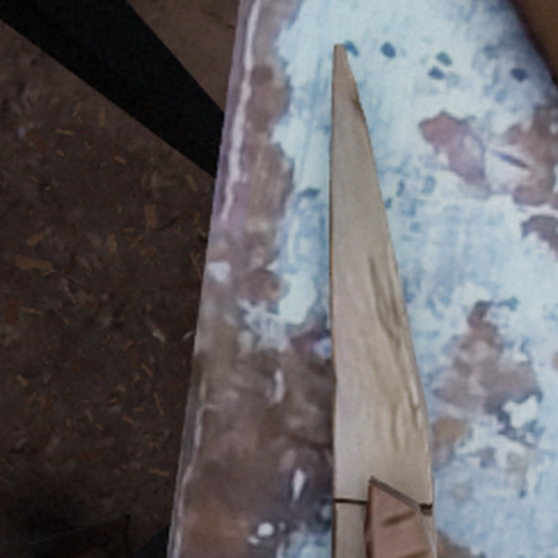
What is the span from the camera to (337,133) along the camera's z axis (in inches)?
4.49

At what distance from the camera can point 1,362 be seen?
107.9 centimetres

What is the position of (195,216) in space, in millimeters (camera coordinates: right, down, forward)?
(-139, -109, 1010)

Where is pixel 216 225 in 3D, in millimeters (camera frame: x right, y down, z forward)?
(-15, -13, 144)

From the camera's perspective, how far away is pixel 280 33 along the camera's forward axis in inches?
5.66

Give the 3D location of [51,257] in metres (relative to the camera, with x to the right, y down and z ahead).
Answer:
(-0.412, -0.028, 1.072)

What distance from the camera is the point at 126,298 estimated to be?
1.03 metres

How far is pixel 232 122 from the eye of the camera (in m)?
0.14

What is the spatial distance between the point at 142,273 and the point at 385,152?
0.93m

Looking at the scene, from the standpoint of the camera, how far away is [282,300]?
0.14 m

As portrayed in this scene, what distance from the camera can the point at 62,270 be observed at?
3.493 feet

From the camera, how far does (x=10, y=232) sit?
1.10 metres

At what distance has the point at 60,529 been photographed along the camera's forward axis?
3.304 feet
